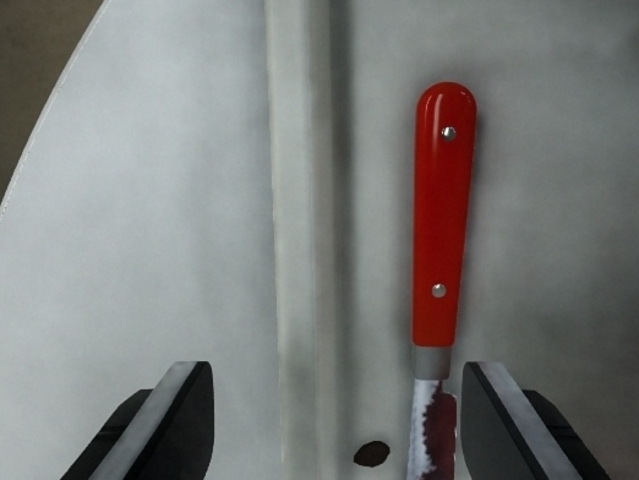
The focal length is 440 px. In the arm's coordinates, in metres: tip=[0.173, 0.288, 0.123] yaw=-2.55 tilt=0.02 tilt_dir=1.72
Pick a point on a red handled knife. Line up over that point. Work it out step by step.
Red handled knife: pixel (435, 196)
Where the gripper would land: (342, 295)
Gap right in the picture: about 0.029 m
Gap up in the picture: about 0.036 m
Picture right, in the arm's axes = (cos(yaw), sin(yaw)) = (cos(-2.55), sin(-2.55)) = (-0.830, -0.558)
Picture up, in the arm's axes = (-sin(yaw), cos(yaw)) = (0.558, -0.830)
Move = gap right * picture right + gap up * picture up = 0.029 * (-0.830, -0.558) + 0.036 * (0.558, -0.830) = (-0.004, -0.046) m
Target = tip + move = (0.173, 0.288) + (-0.004, -0.046) = (0.169, 0.242) m
Distance to move = sqrt((-0.004)^2 + (-0.046)^2) = 0.046 m
Lined up to begin with (within 0.02 m)? 0.046 >= 0.02, so no
